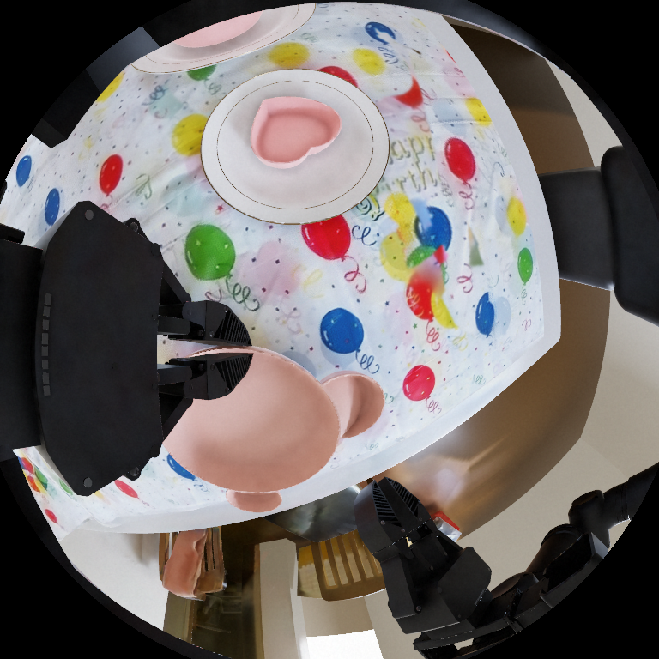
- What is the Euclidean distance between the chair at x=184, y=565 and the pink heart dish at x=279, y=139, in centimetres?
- roughly 117.5 centimetres
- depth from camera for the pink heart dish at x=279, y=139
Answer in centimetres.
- 15.6 centimetres from the camera.
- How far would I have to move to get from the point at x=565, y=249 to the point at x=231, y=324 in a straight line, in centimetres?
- Close to 45.2 centimetres.
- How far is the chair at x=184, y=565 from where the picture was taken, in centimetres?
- Looks like 48.7 centimetres.
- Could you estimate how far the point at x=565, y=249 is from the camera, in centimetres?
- Estimated at 24.1 centimetres.
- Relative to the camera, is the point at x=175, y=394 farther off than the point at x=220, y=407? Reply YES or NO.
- NO
